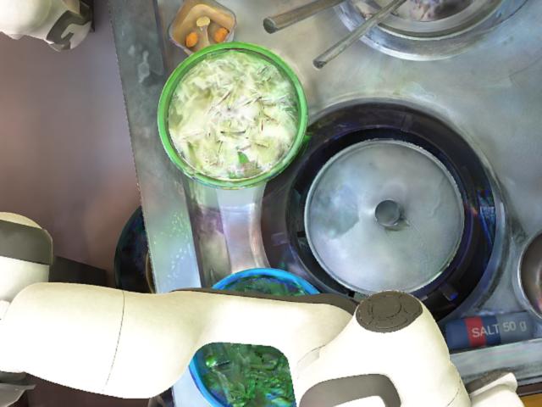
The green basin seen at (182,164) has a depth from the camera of 1.5 m.
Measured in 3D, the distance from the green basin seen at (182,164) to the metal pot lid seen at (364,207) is 0.3 m.
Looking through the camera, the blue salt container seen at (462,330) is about 1.6 m away.
